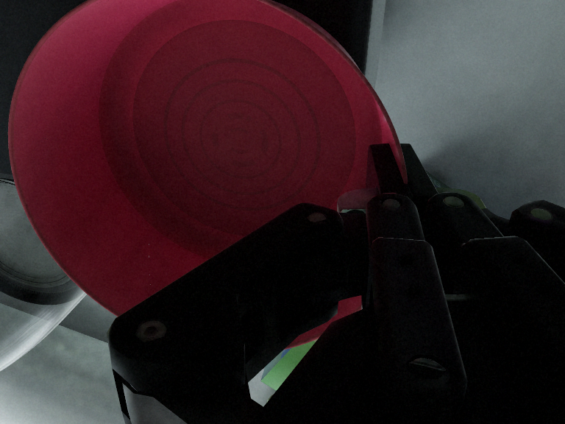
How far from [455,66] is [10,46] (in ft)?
0.91

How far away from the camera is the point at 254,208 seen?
0.694ft

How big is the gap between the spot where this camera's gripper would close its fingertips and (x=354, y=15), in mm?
51

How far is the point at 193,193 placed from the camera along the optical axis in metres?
0.21

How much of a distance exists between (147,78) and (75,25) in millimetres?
48

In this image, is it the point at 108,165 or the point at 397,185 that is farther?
the point at 108,165

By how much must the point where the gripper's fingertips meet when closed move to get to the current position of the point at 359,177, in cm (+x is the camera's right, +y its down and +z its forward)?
(-0.5, 0.0, 2.5)

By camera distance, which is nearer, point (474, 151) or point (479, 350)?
point (479, 350)

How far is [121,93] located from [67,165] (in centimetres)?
3.3

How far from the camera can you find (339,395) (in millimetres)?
80

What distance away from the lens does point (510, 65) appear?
0.36 metres

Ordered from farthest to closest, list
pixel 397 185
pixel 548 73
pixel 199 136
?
1. pixel 548 73
2. pixel 199 136
3. pixel 397 185

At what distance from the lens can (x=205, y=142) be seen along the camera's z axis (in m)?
0.20

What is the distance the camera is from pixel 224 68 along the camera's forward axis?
186 millimetres

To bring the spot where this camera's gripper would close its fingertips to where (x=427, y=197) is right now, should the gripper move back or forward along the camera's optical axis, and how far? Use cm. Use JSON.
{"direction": "back", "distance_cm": 3.7}

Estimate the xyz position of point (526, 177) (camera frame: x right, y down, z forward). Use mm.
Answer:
(179, -25, 397)

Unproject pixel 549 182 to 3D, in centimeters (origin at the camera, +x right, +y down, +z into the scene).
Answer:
(19.6, -2.1, 39.5)

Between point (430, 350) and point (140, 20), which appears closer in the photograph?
point (430, 350)

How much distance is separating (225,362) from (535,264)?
58mm

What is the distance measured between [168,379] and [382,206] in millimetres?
63

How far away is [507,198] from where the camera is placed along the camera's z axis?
40.8cm

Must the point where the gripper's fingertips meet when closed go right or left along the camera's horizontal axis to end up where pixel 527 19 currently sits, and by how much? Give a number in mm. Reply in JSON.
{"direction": "right", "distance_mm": 124}

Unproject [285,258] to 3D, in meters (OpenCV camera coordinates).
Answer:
(0.001, 0.009, 0.110)

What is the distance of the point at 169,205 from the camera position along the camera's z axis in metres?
0.22

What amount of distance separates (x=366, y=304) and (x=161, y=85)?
0.12 metres

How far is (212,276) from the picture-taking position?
4.05 inches

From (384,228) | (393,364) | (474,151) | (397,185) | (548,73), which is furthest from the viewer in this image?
(474,151)
